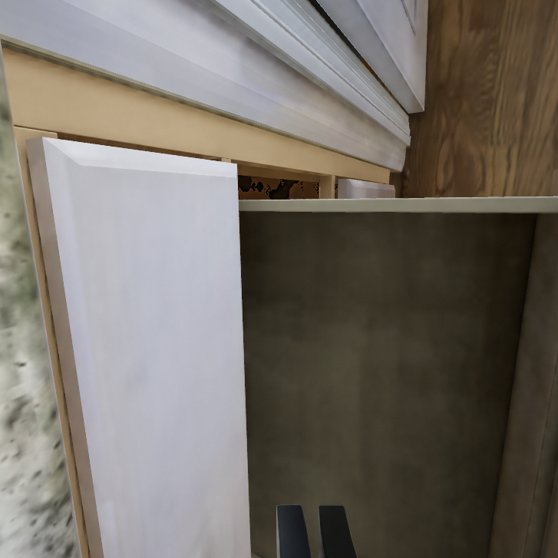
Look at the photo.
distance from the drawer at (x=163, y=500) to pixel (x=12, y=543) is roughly 10.4 cm
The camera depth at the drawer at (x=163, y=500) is 21.6 cm.
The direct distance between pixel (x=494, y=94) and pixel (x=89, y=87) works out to 85.8 cm.
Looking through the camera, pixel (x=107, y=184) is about 16.5 cm away.
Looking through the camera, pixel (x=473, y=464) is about 44.0 cm away.
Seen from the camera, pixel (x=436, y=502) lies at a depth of 47.2 cm.
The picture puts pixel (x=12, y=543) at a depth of 12.4 cm.
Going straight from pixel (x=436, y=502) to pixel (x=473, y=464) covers 8.0 cm.
